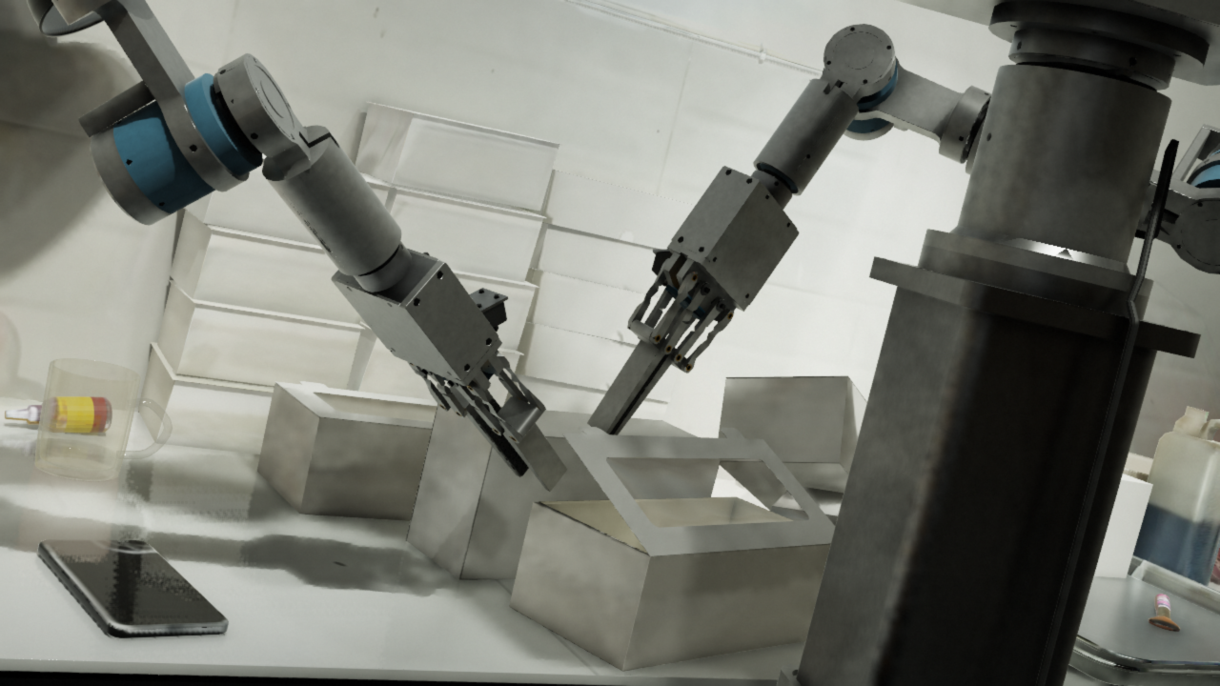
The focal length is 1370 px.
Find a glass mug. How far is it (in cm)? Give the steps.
Pixel: (96, 418)
Opposite edges: (41, 412), (170, 434)
Apparent size = √((170 - 41)² + (434 - 412)²) = 131 px
Real size ≈ 10.3 cm
Depth = focal length × real size / apparent size = 1370 × 10.3 / 131 = 107.7 cm
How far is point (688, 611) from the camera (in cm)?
99.7
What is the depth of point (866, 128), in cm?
117.1
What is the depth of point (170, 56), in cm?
76.9
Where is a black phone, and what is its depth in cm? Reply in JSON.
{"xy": [140, 596], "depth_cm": 86.6}
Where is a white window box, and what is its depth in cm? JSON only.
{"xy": [726, 560], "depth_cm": 101.6}
